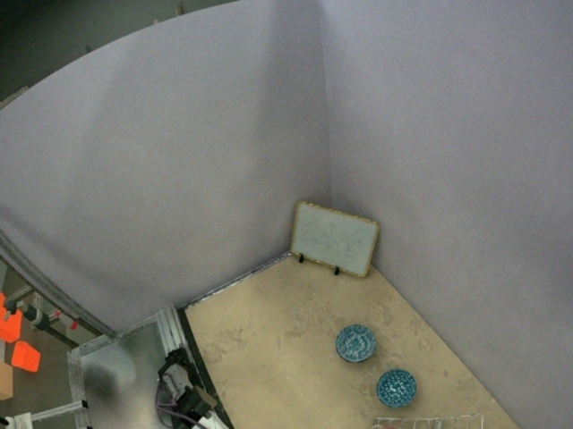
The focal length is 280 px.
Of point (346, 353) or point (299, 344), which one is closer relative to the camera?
point (346, 353)

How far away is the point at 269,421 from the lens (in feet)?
2.140

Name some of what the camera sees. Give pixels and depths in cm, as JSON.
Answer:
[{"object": "white wire dish rack", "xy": [436, 426], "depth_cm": 54.0}, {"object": "whiteboard", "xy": [336, 247], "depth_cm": 97.0}, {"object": "blue patterned bowl", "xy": [357, 341], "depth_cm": 77.4}]

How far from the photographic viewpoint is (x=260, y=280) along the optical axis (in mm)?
1017

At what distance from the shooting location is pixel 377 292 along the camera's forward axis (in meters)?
0.909

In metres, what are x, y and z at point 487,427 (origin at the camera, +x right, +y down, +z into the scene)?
(0.607, 0.645, 0.492)

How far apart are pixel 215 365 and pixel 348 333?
447mm

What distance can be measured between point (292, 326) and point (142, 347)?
0.574 m

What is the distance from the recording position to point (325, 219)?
0.962 metres

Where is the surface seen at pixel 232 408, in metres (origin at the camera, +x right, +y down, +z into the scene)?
(-0.166, 0.597, 0.688)

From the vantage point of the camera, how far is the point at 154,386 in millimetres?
747

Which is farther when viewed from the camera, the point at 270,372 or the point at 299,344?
the point at 299,344

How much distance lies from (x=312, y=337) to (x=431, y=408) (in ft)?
1.496

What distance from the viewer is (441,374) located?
660 mm

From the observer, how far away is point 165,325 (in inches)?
36.00

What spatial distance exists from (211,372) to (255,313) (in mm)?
261

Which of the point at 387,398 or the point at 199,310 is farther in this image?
the point at 199,310

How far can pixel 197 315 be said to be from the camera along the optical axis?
937mm
